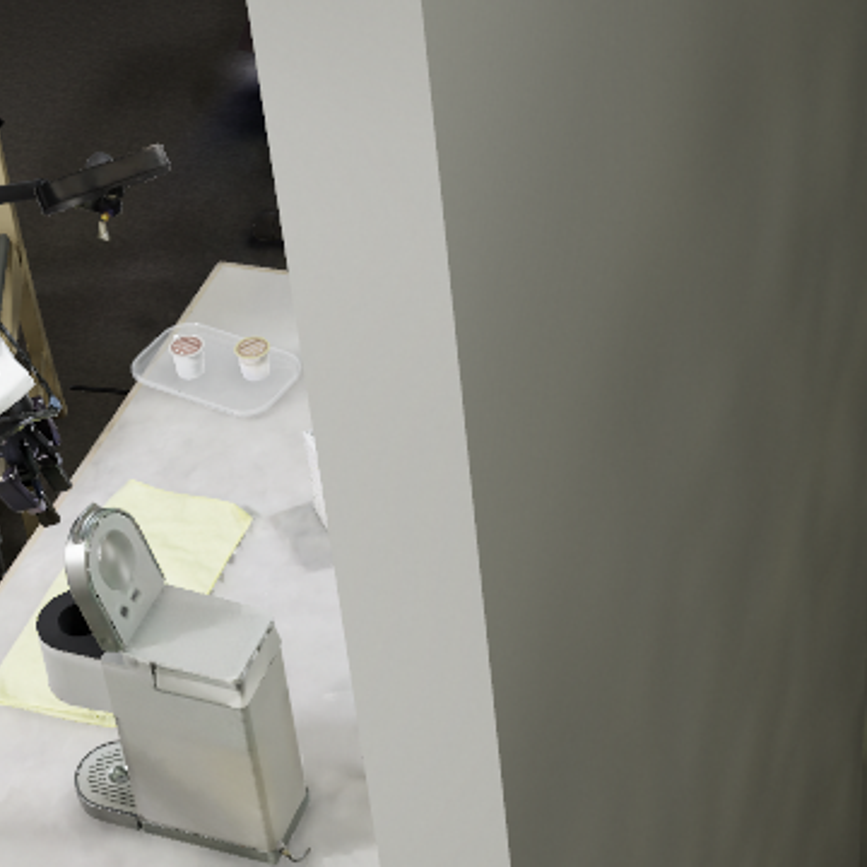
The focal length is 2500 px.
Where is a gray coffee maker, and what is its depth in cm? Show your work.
Position in the image: (203, 670)
Edge pixels: (73, 705), (283, 666)
Size in the image = sqrt((283 - 73)^2 + (705 - 666)^2) = 214 px
True size: about 23.8 cm
Depth = focal length * true size / size in the image = 2500 * 23.8 / 214 = 278.0 cm
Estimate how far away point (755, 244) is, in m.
2.279
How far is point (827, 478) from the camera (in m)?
2.805
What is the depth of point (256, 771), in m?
2.662
